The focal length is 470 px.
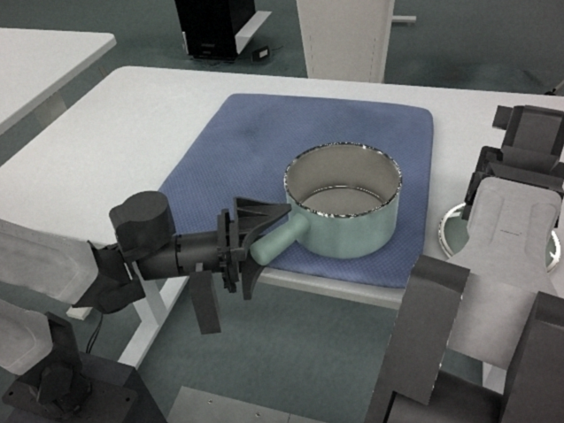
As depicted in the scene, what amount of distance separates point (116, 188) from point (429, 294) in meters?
0.73

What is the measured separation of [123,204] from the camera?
22.19 inches

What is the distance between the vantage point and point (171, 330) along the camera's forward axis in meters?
1.52

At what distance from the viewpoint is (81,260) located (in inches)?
21.26

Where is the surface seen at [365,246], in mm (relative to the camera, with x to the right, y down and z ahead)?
(118, 50, 660)

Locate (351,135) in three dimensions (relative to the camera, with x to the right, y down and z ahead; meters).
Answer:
(0.135, -0.147, 0.902)

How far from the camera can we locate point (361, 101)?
99.3cm

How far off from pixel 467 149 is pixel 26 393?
84.4cm

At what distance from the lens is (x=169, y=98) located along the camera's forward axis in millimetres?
1104

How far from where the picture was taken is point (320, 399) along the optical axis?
1.31 metres

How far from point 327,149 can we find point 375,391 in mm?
517

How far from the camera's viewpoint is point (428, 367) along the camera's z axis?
250mm

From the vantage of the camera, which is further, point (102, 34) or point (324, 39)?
point (324, 39)

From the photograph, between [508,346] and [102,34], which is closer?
[508,346]

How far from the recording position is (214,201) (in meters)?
0.79

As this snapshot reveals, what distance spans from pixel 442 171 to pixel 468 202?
0.39 m

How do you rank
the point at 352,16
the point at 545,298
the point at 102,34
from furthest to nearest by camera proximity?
the point at 352,16
the point at 102,34
the point at 545,298
